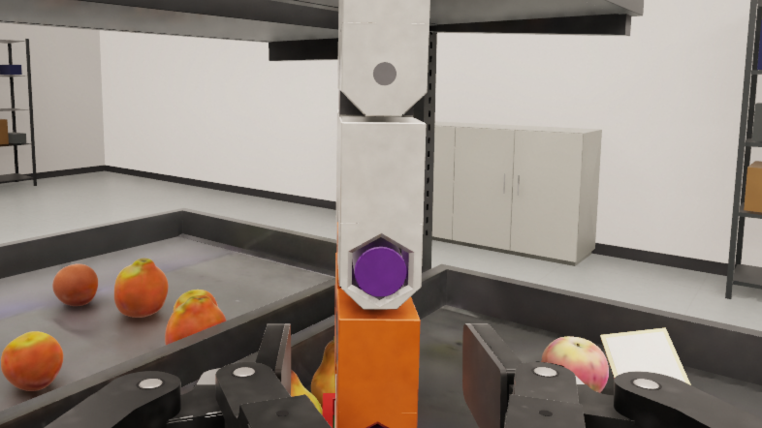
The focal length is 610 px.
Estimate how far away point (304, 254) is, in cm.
140.6
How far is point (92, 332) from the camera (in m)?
1.034
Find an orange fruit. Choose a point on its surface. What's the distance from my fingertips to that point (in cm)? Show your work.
Where the fingertips would meet: pixel (376, 355), depth ≈ 17.7 cm
Orange fruit: pixel (20, 366), depth ≈ 80.8 cm
Ahead = object depth - fingertip depth = 80.8 - 17.7 = 63.1 cm
Right of the fingertips ≈ -41.9 cm
Down from the fingertips ≈ 22.2 cm
Straight-line distance = sqrt(ahead^2 + right^2 + down^2) = sqrt(63.1^2 + (-41.9)^2 + 22.2^2) = 78.9 cm
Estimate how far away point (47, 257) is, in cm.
139.2
